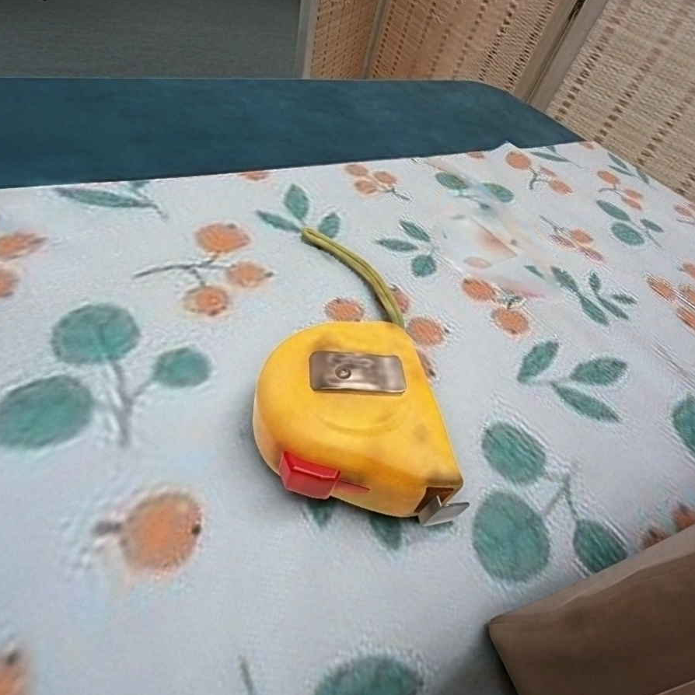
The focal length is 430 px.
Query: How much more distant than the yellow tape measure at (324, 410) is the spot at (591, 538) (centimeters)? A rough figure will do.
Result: Relative to the camera, the spot at (591, 538) is deeper than the yellow tape measure at (324, 410) by 3cm.
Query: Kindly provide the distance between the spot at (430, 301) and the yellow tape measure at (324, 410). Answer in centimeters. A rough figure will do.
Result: The yellow tape measure at (324, 410) lies at a distance from the spot at (430, 301) of about 13cm.
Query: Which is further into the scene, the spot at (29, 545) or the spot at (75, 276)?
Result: Seen from the camera, of the spot at (29, 545) and the spot at (75, 276) the further one is the spot at (75, 276).
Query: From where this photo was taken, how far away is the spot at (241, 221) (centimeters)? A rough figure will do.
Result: The spot at (241, 221) appears at a camera distance of 26cm.
